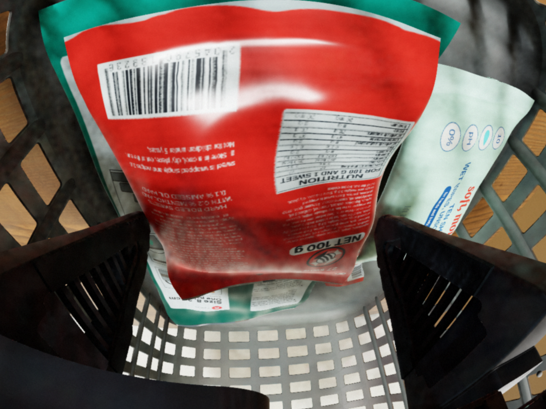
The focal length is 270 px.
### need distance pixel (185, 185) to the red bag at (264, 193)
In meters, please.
0.025 metres

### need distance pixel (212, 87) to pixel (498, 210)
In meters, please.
0.163 metres

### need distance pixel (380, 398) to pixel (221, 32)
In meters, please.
0.348 metres

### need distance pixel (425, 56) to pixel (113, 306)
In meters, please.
0.129 metres

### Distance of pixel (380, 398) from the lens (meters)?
0.236 metres

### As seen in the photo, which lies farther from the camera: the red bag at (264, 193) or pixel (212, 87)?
the red bag at (264, 193)

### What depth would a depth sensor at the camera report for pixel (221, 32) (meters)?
0.059 metres

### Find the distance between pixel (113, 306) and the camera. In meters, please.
0.077 metres

